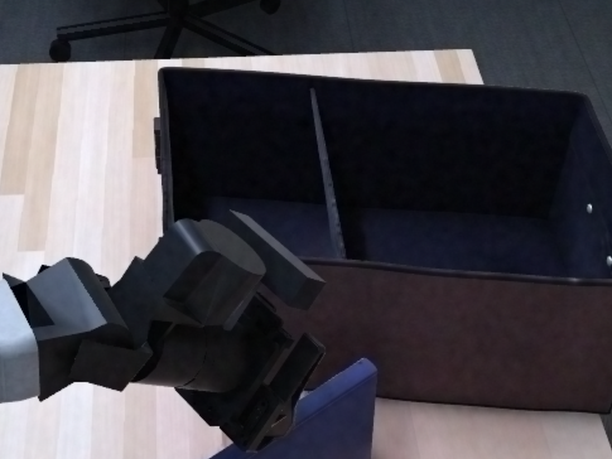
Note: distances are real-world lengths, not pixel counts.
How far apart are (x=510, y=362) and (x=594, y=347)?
8.2cm

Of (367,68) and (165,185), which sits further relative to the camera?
(367,68)

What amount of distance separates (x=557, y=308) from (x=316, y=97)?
0.364 meters

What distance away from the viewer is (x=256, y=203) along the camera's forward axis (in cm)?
137.8

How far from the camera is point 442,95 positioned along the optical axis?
1262 mm

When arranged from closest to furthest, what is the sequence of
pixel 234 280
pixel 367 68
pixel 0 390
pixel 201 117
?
pixel 0 390 < pixel 234 280 < pixel 201 117 < pixel 367 68

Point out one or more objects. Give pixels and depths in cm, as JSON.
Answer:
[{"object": "blue book", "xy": [323, 439], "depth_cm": 103.5}]

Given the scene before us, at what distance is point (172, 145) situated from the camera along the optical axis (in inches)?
52.50

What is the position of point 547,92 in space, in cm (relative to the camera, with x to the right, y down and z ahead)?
(26.2, -14.9, 125.5)

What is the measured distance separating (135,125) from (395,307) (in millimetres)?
565

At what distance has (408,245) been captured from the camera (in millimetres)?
1334

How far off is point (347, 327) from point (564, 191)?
1.148 ft

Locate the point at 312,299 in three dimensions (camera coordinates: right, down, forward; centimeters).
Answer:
(0.5, 5.0, 81.5)

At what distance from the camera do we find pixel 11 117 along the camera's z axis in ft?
4.957

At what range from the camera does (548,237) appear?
1.352 meters

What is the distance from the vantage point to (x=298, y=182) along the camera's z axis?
4.461 feet

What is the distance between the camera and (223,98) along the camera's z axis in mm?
1283
